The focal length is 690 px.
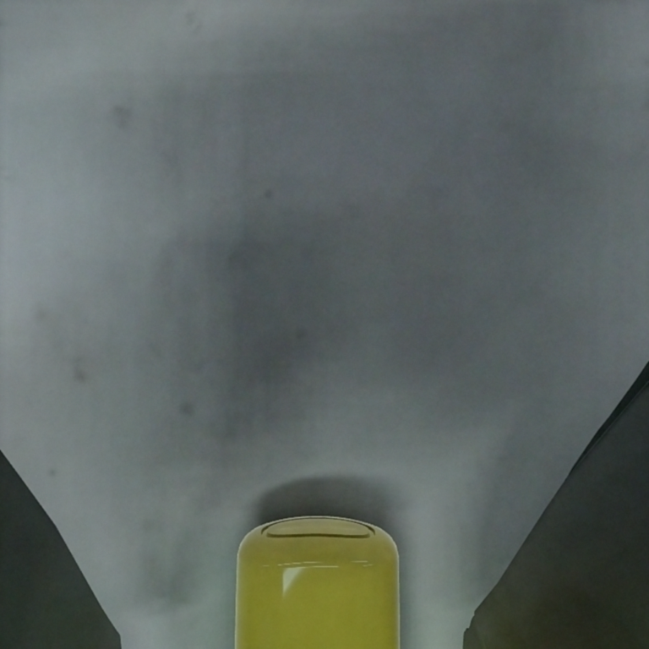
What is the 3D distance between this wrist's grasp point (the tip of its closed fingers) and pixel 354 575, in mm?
8

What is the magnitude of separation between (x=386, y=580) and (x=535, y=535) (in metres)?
0.039

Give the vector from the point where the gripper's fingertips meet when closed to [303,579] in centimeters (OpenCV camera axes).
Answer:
(0.1, -0.3, 0.1)

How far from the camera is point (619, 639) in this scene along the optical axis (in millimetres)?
46

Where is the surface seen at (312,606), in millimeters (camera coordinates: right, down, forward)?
(-2, 38, 93)

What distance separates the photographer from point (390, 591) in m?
0.095

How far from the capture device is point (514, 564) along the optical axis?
0.221ft

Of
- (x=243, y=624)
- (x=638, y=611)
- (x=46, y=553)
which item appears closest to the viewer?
(x=638, y=611)

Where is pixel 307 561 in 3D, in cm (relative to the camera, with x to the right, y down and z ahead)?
(-0.2, 3.2, 9.3)

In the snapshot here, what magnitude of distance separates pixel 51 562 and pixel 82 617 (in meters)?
0.011

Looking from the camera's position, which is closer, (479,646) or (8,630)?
(8,630)

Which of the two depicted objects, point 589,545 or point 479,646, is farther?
point 479,646

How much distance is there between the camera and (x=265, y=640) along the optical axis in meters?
0.094

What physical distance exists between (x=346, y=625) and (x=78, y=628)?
37 mm

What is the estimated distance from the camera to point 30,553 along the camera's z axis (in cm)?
6.2

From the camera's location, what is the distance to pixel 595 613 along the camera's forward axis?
0.163 ft

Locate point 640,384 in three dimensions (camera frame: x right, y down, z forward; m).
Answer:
(0.021, 0.004, 0.047)

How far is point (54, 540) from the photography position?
0.066 m

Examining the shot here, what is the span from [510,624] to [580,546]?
21 mm

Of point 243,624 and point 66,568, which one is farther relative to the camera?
point 243,624

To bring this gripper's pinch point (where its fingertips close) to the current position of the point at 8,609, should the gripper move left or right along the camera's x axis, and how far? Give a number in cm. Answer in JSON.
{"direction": "left", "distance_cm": 2.3}

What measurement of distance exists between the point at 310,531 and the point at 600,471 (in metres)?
0.056

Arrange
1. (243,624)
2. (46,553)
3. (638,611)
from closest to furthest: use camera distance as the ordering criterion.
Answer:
(638,611)
(46,553)
(243,624)

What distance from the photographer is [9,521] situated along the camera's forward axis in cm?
5.9

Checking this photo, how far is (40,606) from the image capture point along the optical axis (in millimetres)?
63
